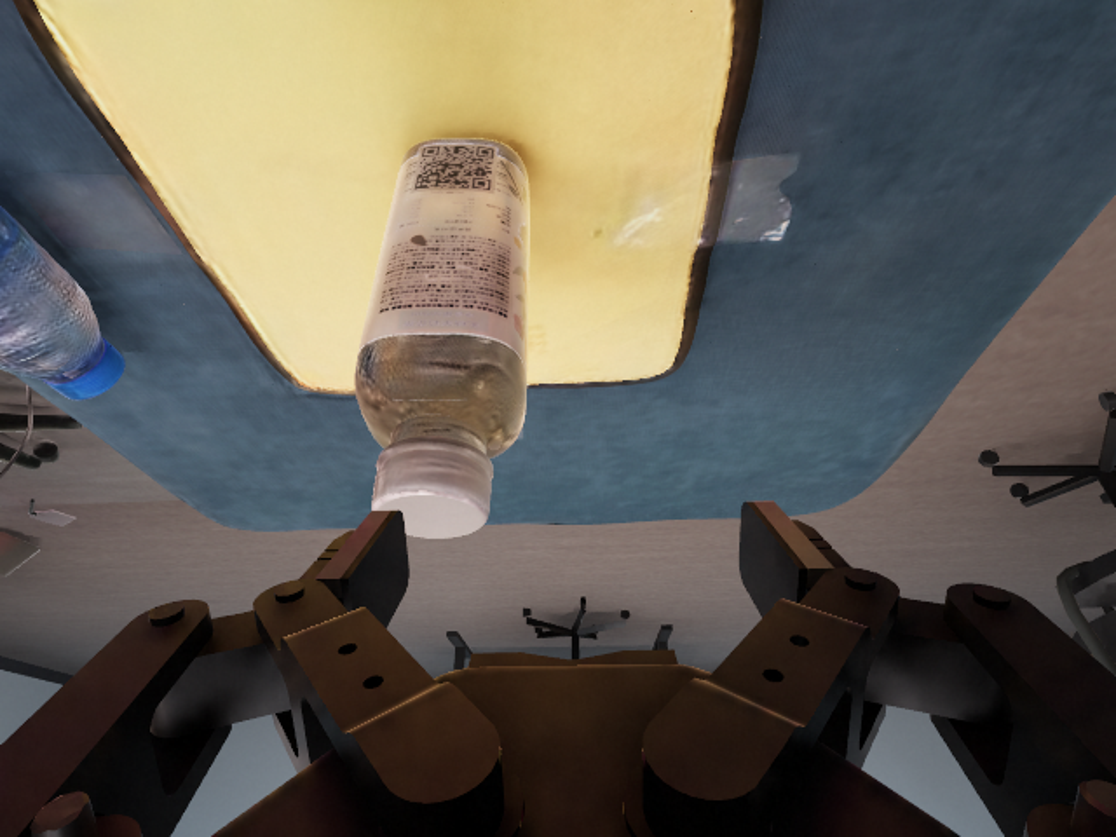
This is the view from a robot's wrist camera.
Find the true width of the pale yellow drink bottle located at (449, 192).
5.9 centimeters
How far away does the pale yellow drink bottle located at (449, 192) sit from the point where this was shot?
24.3 centimeters
